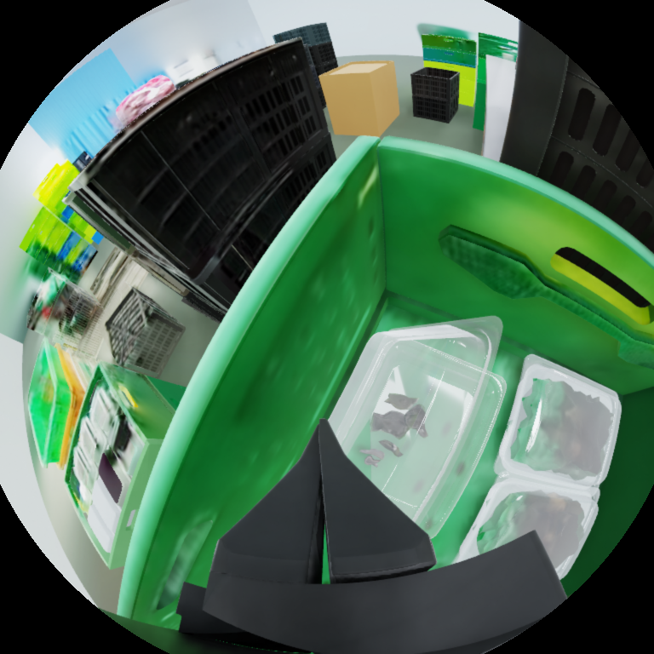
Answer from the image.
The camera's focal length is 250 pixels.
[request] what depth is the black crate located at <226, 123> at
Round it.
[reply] About 32 centimeters
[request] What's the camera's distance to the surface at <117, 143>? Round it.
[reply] About 19 centimeters
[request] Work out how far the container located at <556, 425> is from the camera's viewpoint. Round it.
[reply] About 15 centimeters
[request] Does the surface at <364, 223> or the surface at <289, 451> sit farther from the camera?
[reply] The surface at <289, 451>
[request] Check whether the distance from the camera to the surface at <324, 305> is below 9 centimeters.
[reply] No
